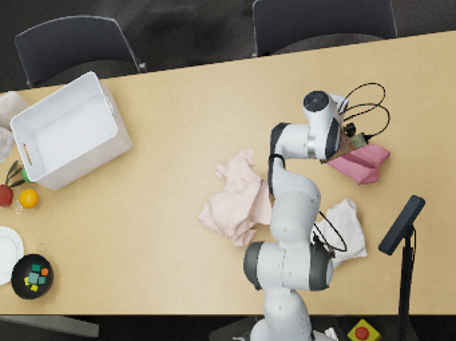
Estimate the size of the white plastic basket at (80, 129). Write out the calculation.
Physical size ≈ 40.1 cm
Opposite edges: (22, 159), (116, 106)
Apparent size = √((116 − 22)² + (159 − 106)²) = 108 px
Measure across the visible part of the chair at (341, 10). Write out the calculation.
Physical size ≈ 45.8 cm
Opposite edges: (254, 23), (391, 4)
Apparent size = √((391 − 254)² + (23 − 4)²) = 138 px
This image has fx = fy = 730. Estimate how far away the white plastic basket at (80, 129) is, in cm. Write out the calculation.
Depth = focal length × physical size ÷ apparent size = 730 × 40.1 ÷ 108 = 271.0 cm
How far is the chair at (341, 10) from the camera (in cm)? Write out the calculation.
Depth = focal length × physical size ÷ apparent size = 730 × 45.8 ÷ 138 = 242.3 cm
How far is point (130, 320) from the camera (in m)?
3.63
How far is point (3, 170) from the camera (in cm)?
292.0
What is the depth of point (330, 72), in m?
2.49
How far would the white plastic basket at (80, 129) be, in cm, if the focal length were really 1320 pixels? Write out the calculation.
Depth = focal length × physical size ÷ apparent size = 1320 × 40.1 ÷ 108 = 490.1 cm
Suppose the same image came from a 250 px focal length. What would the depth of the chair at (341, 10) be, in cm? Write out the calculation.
Depth = focal length × physical size ÷ apparent size = 250 × 45.8 ÷ 138 = 83.0 cm
